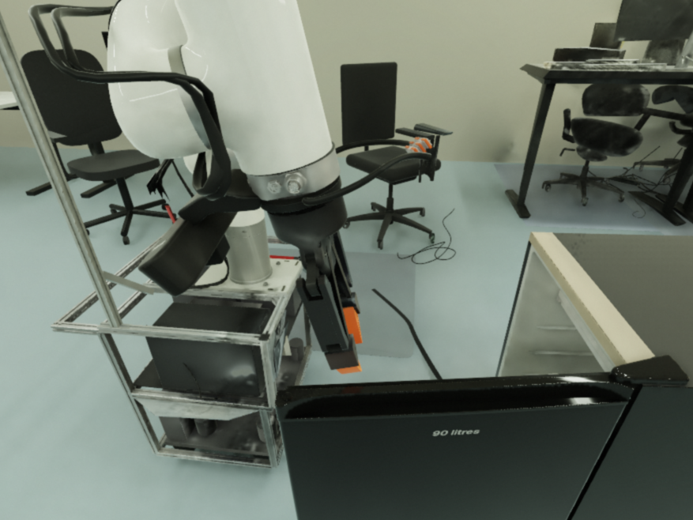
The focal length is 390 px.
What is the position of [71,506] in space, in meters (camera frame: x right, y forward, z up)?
(-0.825, 1.197, -0.742)

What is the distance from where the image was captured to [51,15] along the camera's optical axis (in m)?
0.258

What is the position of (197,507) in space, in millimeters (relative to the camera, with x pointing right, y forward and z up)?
(-444, 1175, -745)

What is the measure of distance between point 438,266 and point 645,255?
1583 millimetres

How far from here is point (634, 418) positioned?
0.516 meters

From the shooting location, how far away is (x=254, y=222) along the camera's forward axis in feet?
3.455

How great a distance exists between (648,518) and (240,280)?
1030 millimetres

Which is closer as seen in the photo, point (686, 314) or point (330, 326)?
point (330, 326)

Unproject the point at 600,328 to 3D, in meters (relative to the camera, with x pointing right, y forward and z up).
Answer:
(0.397, 0.587, -0.107)

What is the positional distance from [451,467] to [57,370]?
1.790 m

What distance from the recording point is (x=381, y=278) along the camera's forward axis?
2.258 metres

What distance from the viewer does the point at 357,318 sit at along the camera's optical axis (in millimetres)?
516

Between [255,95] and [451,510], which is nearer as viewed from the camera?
[255,95]

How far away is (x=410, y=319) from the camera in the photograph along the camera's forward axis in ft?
6.307

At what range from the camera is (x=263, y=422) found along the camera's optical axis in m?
1.101

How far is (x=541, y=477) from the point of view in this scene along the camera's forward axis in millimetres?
575

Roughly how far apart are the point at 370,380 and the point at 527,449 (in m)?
1.087

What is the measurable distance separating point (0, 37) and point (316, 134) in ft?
2.302

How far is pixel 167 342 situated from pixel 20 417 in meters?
0.947

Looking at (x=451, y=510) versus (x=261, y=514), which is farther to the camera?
(x=261, y=514)

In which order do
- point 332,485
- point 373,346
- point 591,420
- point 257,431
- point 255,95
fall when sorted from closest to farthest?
point 255,95 → point 591,420 → point 332,485 → point 257,431 → point 373,346

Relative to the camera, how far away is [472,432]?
51.3 cm

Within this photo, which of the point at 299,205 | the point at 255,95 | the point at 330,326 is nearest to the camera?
the point at 255,95
